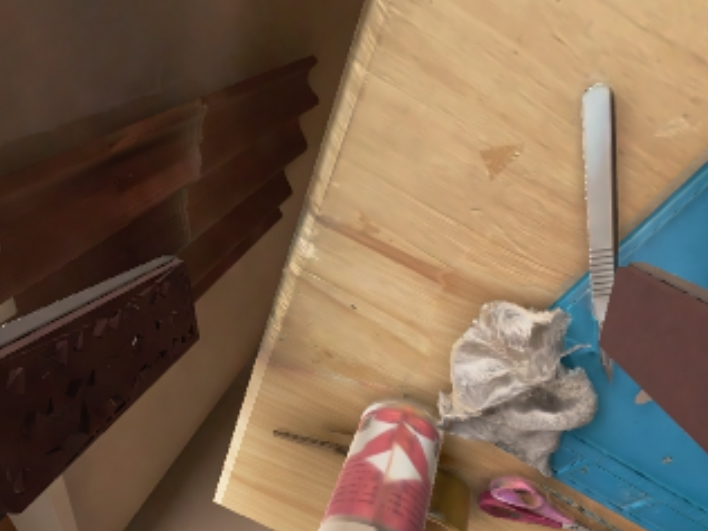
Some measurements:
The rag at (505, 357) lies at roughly 0.20 m from the camera.
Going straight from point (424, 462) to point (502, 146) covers 0.18 m.
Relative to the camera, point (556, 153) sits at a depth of 0.17 m.
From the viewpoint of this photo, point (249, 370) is 1.30 m away.
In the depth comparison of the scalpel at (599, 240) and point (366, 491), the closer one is the scalpel at (599, 240).
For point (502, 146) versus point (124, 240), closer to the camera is point (502, 146).
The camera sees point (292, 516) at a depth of 0.42 m.
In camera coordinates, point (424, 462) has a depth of 0.23 m.
